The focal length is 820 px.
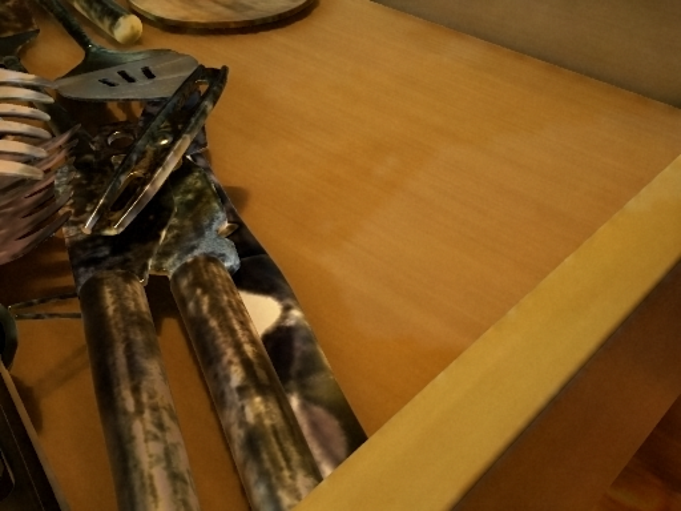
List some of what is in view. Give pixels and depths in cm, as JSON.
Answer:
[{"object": "metal can opener", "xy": [145, 234], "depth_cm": 24.3}, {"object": "metal utensil", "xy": [173, 61], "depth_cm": 35.6}]

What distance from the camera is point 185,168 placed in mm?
272

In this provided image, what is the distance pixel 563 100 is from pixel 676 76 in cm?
4.7

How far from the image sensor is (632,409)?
193 mm

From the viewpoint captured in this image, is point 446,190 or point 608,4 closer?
point 446,190

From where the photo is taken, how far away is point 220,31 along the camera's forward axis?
40.7 cm

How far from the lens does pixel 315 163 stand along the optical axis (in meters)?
0.314

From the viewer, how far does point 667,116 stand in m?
0.348

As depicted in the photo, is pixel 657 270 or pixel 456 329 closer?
pixel 657 270

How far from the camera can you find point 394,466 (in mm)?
121

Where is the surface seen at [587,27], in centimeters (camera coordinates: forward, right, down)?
(36.5, 11.0, -10.2)

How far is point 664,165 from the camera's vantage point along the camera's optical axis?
31.7cm

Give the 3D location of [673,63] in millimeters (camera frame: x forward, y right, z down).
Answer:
(347, 141, -81)

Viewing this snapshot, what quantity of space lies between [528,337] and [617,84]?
26.0cm

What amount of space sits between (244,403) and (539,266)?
0.384 feet

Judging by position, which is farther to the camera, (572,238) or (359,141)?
(359,141)

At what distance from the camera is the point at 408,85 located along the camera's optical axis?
14.37 inches
